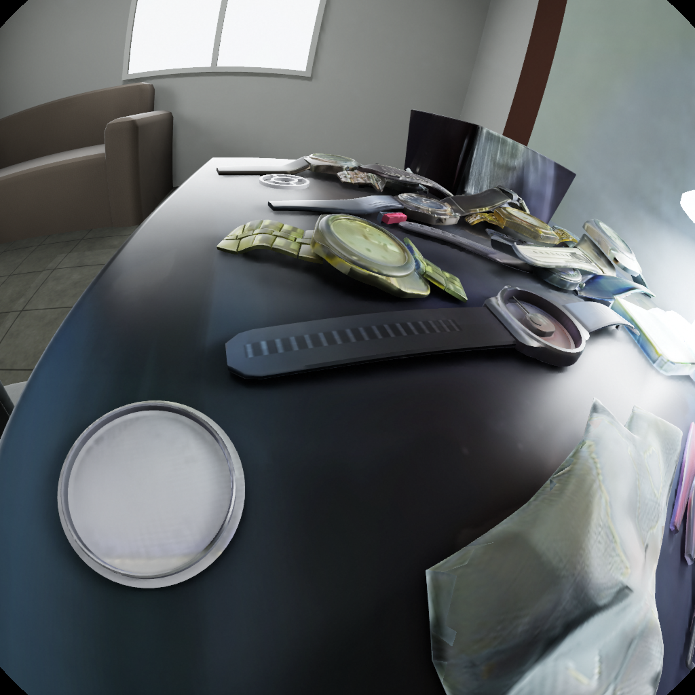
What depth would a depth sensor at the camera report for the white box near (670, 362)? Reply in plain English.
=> The distance between the lens and the white box near (670, 362) is 132 millimeters.
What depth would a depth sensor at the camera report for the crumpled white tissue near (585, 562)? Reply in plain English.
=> The distance between the lens and the crumpled white tissue near (585, 562) is 43 millimeters.
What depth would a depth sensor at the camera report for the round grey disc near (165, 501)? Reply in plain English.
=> The distance between the lens and the round grey disc near (165, 501) is 54 millimeters.
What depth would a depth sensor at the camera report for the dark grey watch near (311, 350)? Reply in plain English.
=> The distance between the lens and the dark grey watch near (311, 350) is 88 millimeters.
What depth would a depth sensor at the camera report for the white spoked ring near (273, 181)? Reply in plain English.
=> The distance between the lens and the white spoked ring near (273, 181) is 223 millimeters.
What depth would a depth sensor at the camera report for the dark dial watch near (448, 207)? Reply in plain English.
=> The distance between the lens and the dark dial watch near (448, 207) is 216 millimeters.
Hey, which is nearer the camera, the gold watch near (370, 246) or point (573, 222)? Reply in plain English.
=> For the gold watch near (370, 246) versus point (573, 222), closer to the camera is the gold watch near (370, 246).
